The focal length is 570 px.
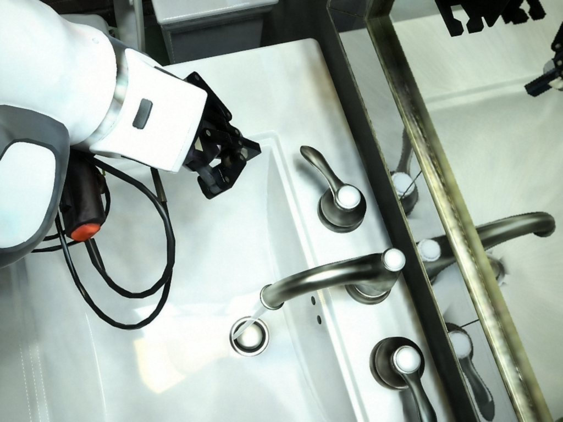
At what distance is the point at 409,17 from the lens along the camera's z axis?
1.807 ft

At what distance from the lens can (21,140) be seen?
339 millimetres

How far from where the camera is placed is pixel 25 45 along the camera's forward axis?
335mm

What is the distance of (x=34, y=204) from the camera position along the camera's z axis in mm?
360

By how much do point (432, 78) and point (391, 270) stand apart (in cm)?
22.2

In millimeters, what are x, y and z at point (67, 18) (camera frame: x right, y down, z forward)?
(-530, -477, 1423)

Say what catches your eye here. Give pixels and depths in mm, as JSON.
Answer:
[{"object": "running water", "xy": [257, 315], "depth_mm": 709}, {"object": "white-capped metal knob", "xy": [388, 256], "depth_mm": 646}, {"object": "faucet handle", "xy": [402, 364], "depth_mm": 647}]

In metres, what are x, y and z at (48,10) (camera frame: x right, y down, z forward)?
(-0.146, -0.126, 0.361)

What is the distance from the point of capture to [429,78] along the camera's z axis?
53.9cm

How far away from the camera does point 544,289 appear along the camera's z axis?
43.7 cm

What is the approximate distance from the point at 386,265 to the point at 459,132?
0.195 metres

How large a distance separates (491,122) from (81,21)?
1.240 meters

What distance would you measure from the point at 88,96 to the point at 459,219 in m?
0.350

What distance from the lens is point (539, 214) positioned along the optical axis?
0.421 metres

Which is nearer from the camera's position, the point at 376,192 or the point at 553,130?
the point at 553,130

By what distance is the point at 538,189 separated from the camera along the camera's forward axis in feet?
1.361

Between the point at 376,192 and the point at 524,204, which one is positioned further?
the point at 376,192

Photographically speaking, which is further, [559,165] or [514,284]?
[514,284]
